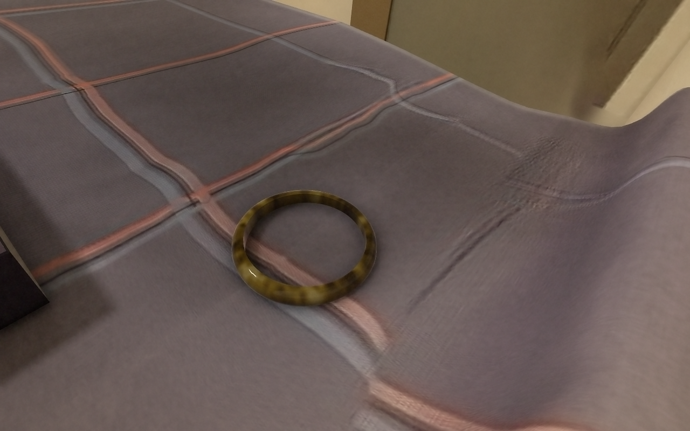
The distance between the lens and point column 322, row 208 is 17.0 centimeters.
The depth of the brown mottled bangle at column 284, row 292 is 12.9 centimeters.
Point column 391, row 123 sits 23.1 centimeters from the camera.
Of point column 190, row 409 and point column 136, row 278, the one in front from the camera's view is point column 190, row 409.
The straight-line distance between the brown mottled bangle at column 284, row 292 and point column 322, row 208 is 5.4 centimeters.
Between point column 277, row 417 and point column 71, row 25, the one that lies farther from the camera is point column 71, row 25.
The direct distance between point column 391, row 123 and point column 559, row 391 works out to 17.9 centimeters.
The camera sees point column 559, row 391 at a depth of 9.5 centimeters.
